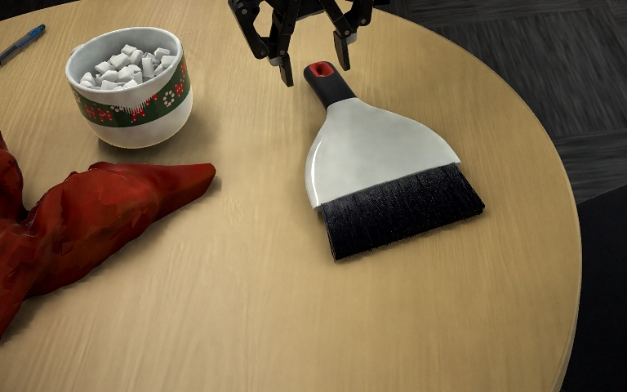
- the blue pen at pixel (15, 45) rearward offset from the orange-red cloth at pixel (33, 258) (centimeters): 33.6
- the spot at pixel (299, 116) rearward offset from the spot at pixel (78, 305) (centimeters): 16.8
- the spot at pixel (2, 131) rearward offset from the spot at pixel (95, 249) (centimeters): 19.3
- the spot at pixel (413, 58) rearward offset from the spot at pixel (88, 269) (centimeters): 20.1
